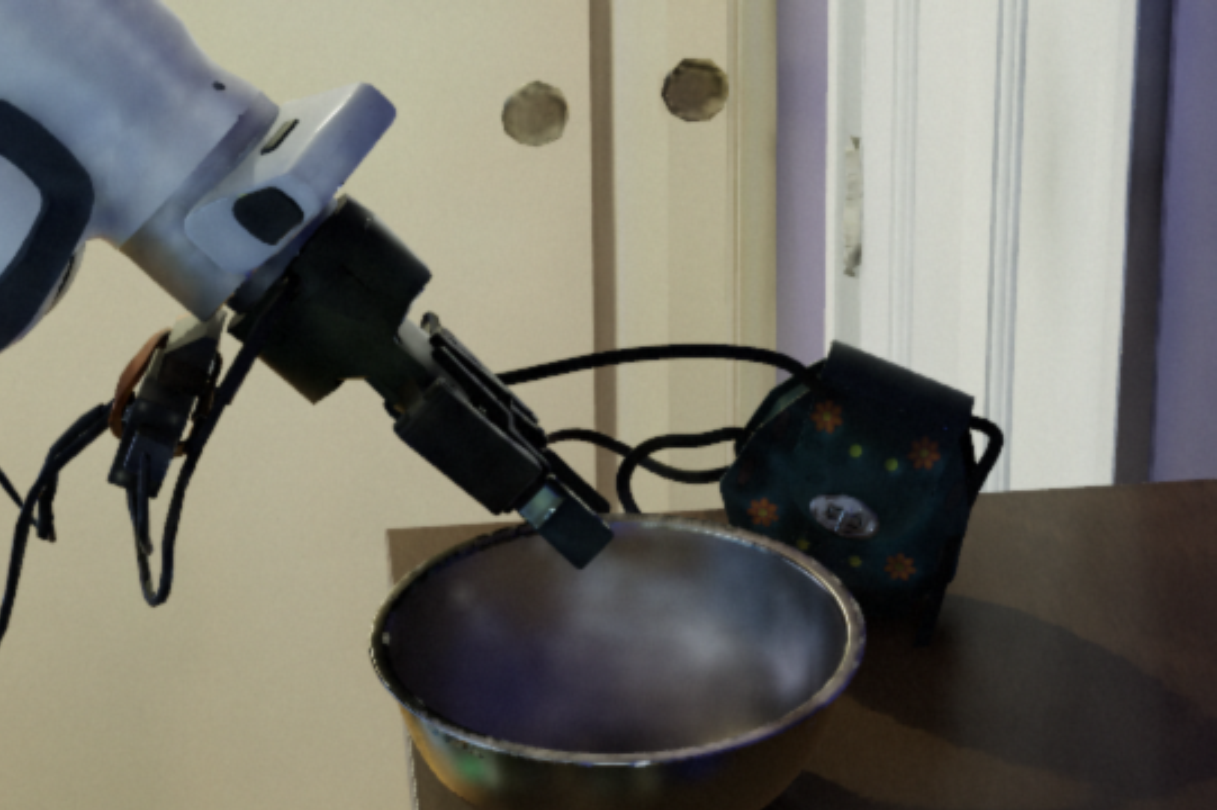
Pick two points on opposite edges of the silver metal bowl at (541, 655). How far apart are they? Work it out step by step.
Real size ≈ 18.0 cm
Opposite edges: (382, 684), (847, 684)
Size in pixels = 847 − 382 = 465 px
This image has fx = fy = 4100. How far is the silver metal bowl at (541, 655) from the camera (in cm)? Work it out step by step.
Depth = focal length × real size / size in pixels = 4100 × 18.0 / 465 = 158.7 cm
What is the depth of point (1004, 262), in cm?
266.6
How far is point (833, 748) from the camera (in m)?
1.69
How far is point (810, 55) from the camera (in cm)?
347.2
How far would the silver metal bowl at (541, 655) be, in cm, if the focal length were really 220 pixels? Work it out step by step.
Depth = focal length × real size / size in pixels = 220 × 18.0 / 465 = 8.5 cm
